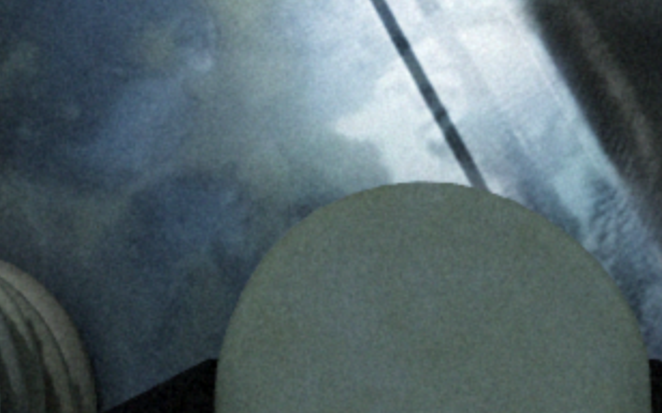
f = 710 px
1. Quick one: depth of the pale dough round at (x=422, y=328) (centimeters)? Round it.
11cm
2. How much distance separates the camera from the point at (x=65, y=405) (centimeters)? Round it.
16cm
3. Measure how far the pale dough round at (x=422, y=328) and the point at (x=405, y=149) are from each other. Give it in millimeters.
64mm
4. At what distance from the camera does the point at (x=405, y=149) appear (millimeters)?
170mm
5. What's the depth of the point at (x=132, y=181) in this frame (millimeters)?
180mm
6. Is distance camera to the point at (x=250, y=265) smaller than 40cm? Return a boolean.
True
